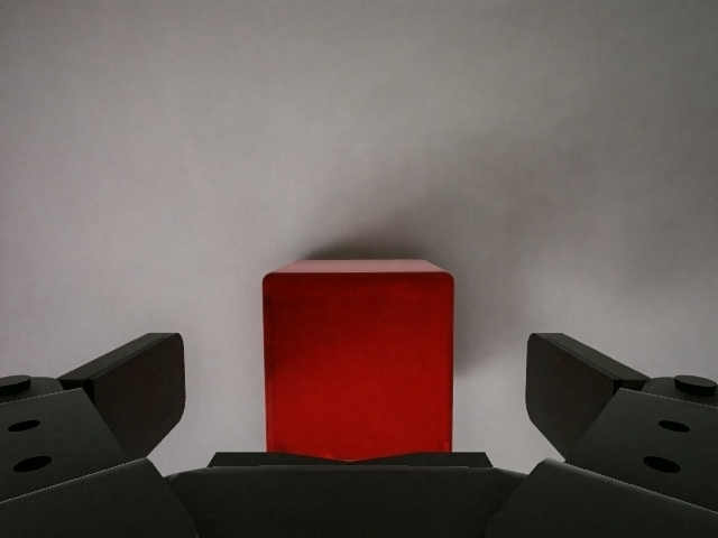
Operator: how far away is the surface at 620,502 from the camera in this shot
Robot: That's 2.6 cm.
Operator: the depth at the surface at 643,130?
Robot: Somewhere near 14.8 cm.
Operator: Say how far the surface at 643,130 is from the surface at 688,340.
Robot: That's roughly 7.4 cm.
